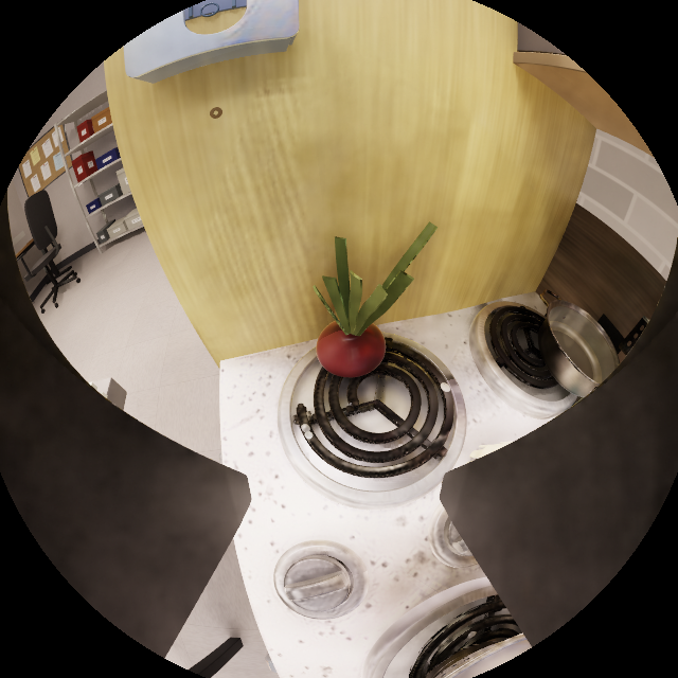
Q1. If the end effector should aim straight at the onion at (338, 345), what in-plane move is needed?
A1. left: 0.3cm and up: 3.9cm

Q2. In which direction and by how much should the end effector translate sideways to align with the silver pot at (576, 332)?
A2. right: 25.0cm

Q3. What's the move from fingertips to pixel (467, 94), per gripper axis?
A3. right: 7.4cm, up: 19.3cm and forward: 2.7cm

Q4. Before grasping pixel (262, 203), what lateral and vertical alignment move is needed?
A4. left: 4.4cm and up: 11.9cm

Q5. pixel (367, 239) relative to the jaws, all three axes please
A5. right: 1.6cm, up: 10.8cm and forward: 9.2cm

